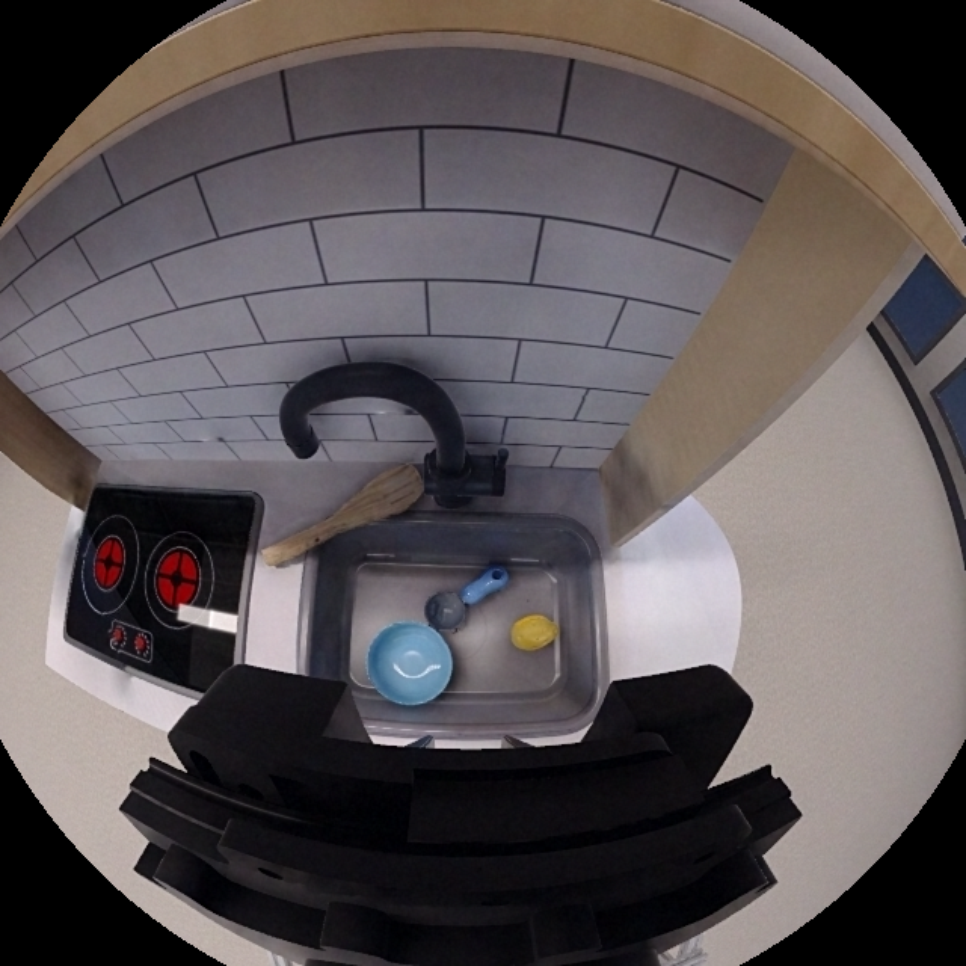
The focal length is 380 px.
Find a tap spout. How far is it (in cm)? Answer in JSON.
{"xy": [435, 399], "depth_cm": 19.8}
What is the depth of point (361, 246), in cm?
13.6
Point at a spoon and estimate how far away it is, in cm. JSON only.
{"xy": [449, 606], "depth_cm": 32.4}
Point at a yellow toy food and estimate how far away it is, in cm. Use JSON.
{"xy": [544, 630], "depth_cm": 29.6}
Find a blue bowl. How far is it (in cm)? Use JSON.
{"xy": [417, 670], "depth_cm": 29.8}
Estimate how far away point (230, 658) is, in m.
0.23
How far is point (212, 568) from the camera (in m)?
0.26
